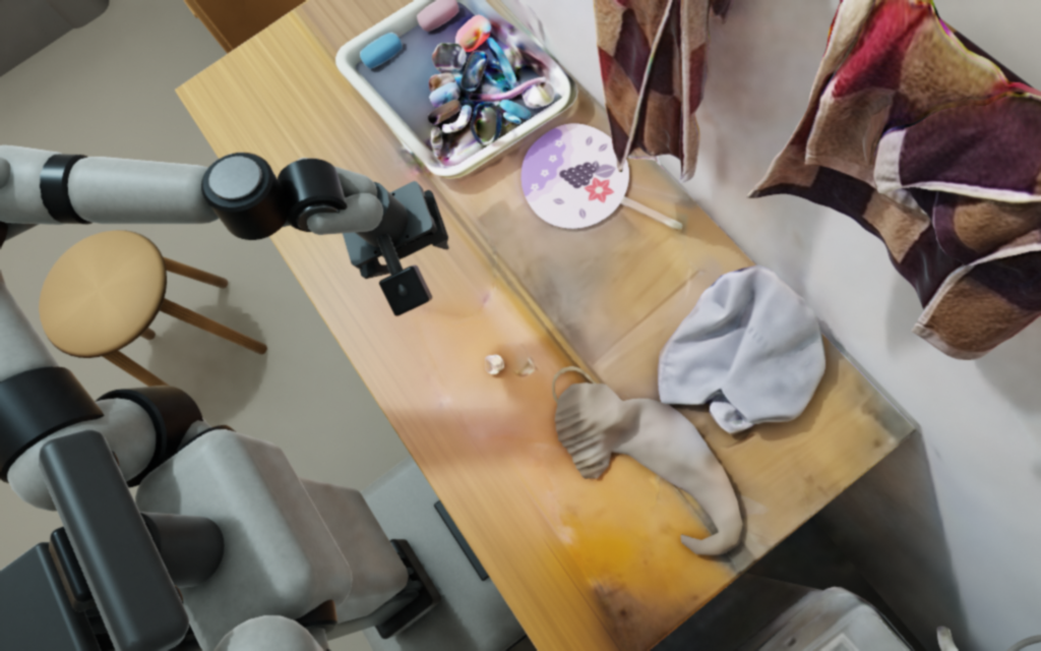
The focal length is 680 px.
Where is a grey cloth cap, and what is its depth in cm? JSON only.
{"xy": [777, 337], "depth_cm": 85.5}
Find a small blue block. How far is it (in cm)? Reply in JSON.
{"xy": [390, 44], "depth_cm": 112.0}
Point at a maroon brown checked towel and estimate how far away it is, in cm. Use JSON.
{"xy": [649, 52], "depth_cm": 65.8}
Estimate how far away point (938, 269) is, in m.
0.508
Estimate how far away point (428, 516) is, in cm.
152.2
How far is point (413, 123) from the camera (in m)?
1.105
